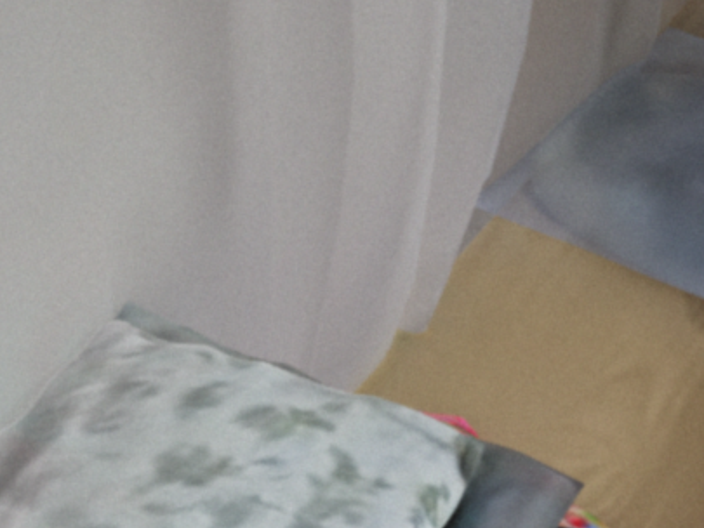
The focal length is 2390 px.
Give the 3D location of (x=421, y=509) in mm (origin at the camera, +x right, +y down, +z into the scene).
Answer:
(24, 86, 843)

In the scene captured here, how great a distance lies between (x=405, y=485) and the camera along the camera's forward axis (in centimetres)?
84.8

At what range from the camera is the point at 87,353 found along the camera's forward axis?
0.917 m

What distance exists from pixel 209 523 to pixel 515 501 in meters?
0.111

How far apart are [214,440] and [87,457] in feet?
0.153

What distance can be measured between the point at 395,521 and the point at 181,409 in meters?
0.097

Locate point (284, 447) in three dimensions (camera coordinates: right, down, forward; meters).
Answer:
(-0.024, 0.066, 0.865)

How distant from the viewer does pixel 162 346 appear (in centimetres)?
91.8

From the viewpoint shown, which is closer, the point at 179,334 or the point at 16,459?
the point at 16,459

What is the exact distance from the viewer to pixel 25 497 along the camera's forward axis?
2.814 ft

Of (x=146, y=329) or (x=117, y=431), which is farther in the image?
(x=146, y=329)

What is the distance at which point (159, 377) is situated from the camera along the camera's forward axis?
0.896m

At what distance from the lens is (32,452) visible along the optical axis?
871mm

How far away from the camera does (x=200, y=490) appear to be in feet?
2.793

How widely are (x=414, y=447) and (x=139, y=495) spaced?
0.100 metres

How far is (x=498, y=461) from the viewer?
2.871ft

